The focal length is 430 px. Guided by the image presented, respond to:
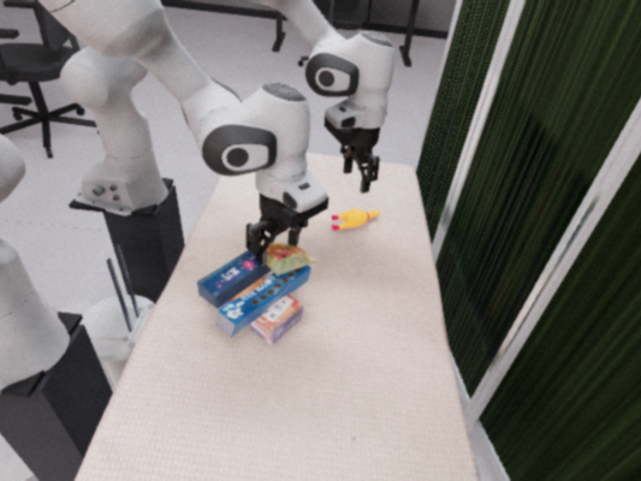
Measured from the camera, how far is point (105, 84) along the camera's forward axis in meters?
0.87

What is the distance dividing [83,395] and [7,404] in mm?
125

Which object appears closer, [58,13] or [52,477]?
[58,13]

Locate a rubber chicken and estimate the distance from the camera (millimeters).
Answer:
(351, 218), 1118 millimeters

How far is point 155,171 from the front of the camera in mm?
1122

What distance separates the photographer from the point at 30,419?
81.1 centimetres

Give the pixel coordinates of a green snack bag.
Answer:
[294,260]

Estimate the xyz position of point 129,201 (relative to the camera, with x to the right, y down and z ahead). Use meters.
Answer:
(-0.479, -0.098, 1.099)

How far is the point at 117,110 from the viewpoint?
3.098 ft

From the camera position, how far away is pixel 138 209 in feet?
3.67

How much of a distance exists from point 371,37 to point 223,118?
14.77 inches

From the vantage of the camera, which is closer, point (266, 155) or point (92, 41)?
point (92, 41)

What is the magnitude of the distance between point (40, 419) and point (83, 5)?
72.0 cm

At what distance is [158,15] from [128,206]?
0.70m

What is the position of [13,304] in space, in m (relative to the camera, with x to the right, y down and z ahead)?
(-0.469, 0.099, 0.678)

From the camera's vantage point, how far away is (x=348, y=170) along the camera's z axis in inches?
42.65

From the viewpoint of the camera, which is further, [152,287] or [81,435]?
[152,287]

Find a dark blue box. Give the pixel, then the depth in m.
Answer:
(217, 295), 0.821 m

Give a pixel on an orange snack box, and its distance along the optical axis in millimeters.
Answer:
[283, 321], 834 millimeters

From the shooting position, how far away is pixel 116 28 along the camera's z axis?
48.2 centimetres

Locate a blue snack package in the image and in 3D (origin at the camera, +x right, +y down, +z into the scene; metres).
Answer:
(248, 313), at (-0.131, 0.133, 0.791)

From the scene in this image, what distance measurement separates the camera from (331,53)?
84.5cm
